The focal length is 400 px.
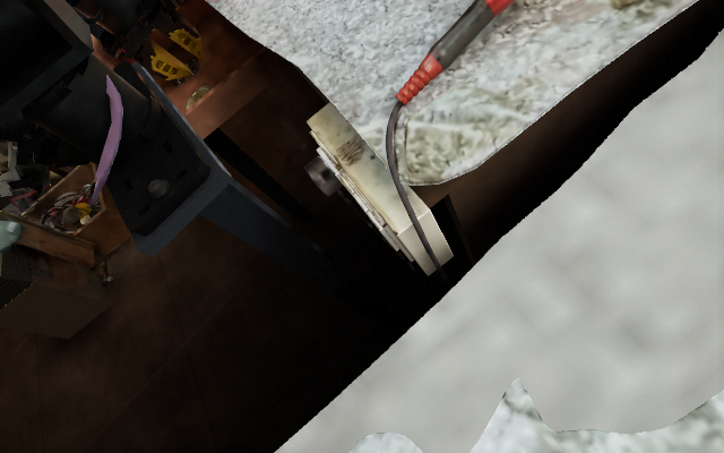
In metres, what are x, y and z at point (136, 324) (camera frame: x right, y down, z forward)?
(-0.736, 0.319, 1.302)

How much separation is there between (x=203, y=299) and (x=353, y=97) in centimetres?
113.4

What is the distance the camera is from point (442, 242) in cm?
28.7

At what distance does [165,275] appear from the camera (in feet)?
4.406

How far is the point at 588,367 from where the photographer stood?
166mm

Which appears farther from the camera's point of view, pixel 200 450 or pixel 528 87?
pixel 200 450

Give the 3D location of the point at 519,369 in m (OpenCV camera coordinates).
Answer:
(0.070, 0.063, 0.177)

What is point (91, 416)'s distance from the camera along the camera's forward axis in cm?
121.7

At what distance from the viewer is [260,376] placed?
3.473 ft

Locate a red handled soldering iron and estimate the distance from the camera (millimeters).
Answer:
[472,25], 230 millimeters

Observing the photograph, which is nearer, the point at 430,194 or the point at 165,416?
the point at 430,194

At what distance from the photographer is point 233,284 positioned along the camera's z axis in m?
1.219

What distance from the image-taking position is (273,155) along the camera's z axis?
1386 millimetres

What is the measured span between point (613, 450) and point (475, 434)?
0.052 m

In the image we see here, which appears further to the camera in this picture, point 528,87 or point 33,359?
point 33,359

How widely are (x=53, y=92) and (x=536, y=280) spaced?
31.4cm

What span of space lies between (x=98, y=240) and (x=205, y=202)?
1403mm

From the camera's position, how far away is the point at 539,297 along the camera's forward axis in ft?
0.608
